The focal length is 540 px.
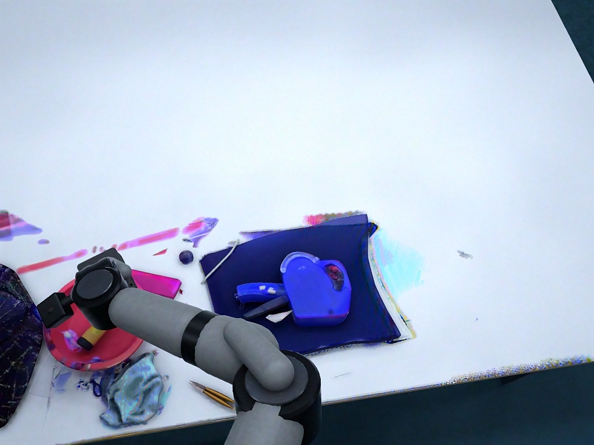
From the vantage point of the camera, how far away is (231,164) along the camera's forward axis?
119.1cm

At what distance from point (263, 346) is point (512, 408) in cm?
151.0

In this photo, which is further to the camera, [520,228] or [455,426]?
[455,426]

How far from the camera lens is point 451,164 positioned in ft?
4.066

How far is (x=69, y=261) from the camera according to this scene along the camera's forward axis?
41.71 inches

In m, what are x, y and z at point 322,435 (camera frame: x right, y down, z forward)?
(0.079, 0.663, 1.678)

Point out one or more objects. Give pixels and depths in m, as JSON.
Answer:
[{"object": "thread snips", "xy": [214, 396], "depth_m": 0.959}, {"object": "light blue rag", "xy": [130, 390], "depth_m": 0.937}]

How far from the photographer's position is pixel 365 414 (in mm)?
1716

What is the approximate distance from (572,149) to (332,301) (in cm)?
73.2

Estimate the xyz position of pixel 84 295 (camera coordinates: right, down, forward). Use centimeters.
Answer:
(-26.0, 9.0, 66.2)

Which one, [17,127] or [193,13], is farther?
[193,13]

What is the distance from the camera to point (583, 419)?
1.766m

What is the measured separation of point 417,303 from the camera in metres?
1.080

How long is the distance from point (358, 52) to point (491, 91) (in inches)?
13.71

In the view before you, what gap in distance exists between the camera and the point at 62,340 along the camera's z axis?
0.969m

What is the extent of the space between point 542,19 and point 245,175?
0.960m

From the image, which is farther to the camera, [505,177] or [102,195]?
[505,177]

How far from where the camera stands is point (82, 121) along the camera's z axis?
1209 mm
